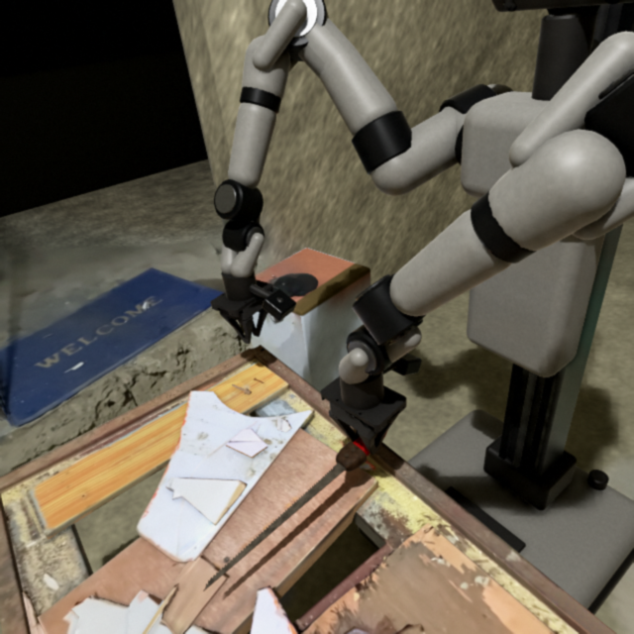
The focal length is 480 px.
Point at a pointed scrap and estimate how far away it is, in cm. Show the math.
Position in the image: (248, 444)
Edges: (239, 452), (258, 435)
Apparent size = √((258 - 239)² + (452 - 435)²) = 25 px
Real size ≈ 4.4 cm
Distance = focal length · real size / apparent size = 480 · 4.4 / 25 = 84.5 cm
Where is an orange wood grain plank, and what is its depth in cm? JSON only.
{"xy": [48, 500], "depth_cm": 75.4}
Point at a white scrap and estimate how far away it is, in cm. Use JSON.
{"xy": [211, 502], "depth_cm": 70.7}
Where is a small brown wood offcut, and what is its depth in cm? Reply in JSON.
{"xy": [187, 611], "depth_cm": 58.2}
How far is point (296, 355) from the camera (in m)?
1.569
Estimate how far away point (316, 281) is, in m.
1.571
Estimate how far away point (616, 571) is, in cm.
103.1
